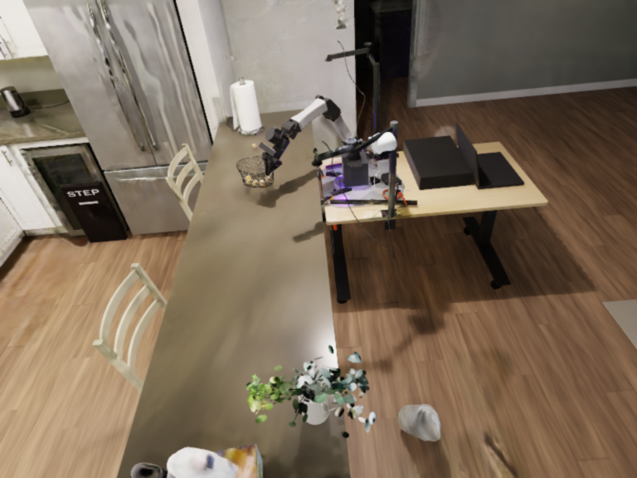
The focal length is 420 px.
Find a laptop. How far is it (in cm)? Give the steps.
Position in the image: (492, 171)
Edges: (456, 128), (502, 187)
Apparent span = √((502 − 456)² + (187 − 128)²) = 75 px
Real span ≈ 44.4 cm
Depth = focal length × real span / apparent span = 420 × 44.4 / 75 = 248.6 cm
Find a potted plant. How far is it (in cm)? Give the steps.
Position in the image: (362, 380)
Edges: (247, 400), (368, 385)
Apparent span = √((368 − 247)² + (400 − 385)²) = 122 px
Real span ≈ 31.7 cm
Depth = focal length × real span / apparent span = 420 × 31.7 / 122 = 109.1 cm
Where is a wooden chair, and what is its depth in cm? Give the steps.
Position in the image: (138, 272)
Edges: (116, 369), (145, 271)
Apparent span = √((145 − 116)² + (369 − 271)²) = 102 px
Real span ≈ 42.5 cm
Depth = focal length × real span / apparent span = 420 × 42.5 / 102 = 175.0 cm
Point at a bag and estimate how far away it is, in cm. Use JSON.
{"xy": [425, 429], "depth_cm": 175.8}
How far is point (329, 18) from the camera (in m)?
3.136
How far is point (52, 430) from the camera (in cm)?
225.5
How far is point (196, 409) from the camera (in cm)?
129.4
